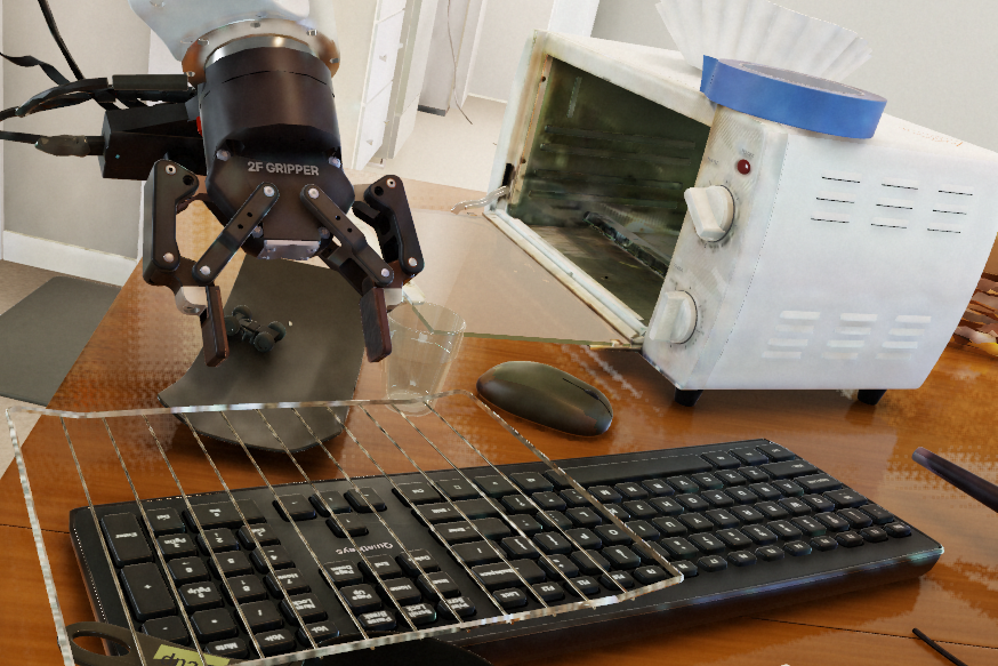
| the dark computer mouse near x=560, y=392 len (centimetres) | 9.0 |
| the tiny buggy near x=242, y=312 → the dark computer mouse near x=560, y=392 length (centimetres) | 21.7 |
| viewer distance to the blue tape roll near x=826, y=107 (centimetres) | 61.0 |
